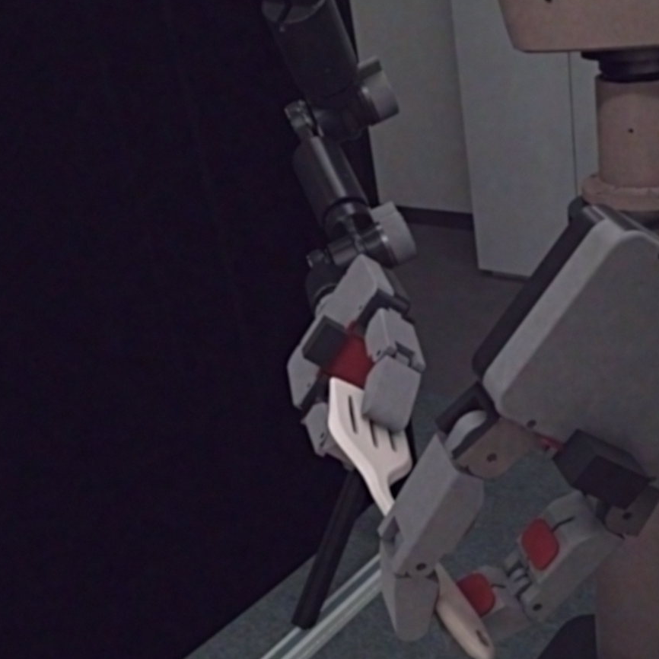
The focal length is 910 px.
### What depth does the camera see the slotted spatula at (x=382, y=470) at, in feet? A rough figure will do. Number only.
2

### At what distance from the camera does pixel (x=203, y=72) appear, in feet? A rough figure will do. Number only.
6

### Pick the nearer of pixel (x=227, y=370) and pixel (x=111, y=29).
pixel (x=111, y=29)

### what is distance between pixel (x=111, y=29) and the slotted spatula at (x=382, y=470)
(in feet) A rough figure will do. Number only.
4

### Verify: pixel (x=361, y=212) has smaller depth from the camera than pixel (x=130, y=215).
yes

